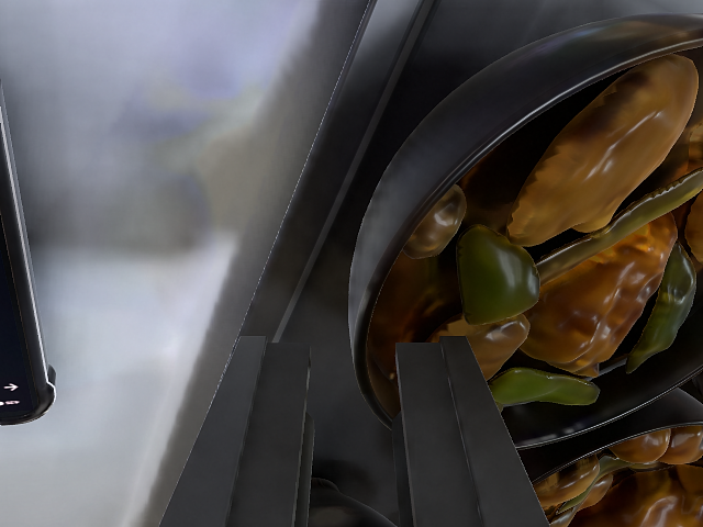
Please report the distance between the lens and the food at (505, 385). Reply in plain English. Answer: Its depth is about 12.5cm.
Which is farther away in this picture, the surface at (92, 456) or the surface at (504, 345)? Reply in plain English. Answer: That would be the surface at (92, 456).
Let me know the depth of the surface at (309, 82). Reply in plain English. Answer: I'd estimate 12.8cm.
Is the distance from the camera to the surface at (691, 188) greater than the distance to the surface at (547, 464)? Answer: No
